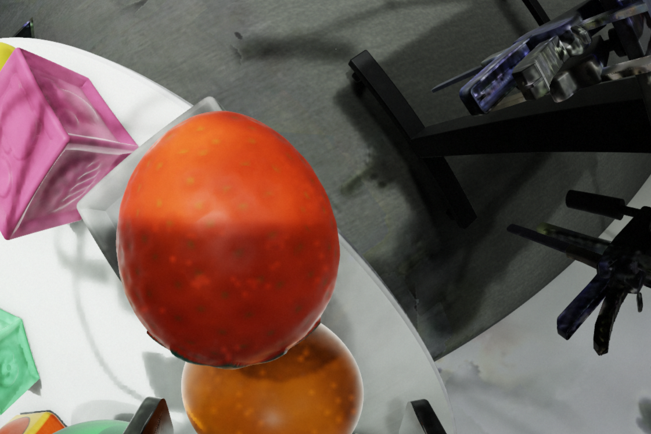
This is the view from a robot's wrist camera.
**Question:** Which way should you move, and how far in each direction, so you point directly at the surface at (437, 398)?
[1] right 10 cm; up 5 cm [2] left 10 cm; up 5 cm [3] right 10 cm; down 5 cm [4] left 10 cm; down 5 cm
**Answer:** [3] right 10 cm; down 5 cm

**Question:** Which way should you move, and how far in each direction, so you point directly at the surface at (24, 277)?
[1] right 17 cm; down 3 cm [2] left 17 cm; down 3 cm [3] left 17 cm; up 3 cm [4] right 17 cm; up 3 cm
**Answer:** [3] left 17 cm; up 3 cm

**Question:** Which way should you move, and how far in each direction, so you point directly at the surface at (542, 116)?
[1] left 33 cm; down 17 cm [2] left 33 cm; up 17 cm [3] right 33 cm; down 17 cm [4] right 33 cm; up 17 cm
**Answer:** [4] right 33 cm; up 17 cm

**Question:** How far ahead of the fingertips is the surface at (437, 398), measured along the gripper's pointing direction?
[1] 3 cm [2] 4 cm [3] 7 cm [4] 10 cm
**Answer:** [2] 4 cm

**Question:** I'd like the distance from the camera to the surface at (542, 116).
[1] 46 cm [2] 27 cm [3] 80 cm
**Answer:** [2] 27 cm

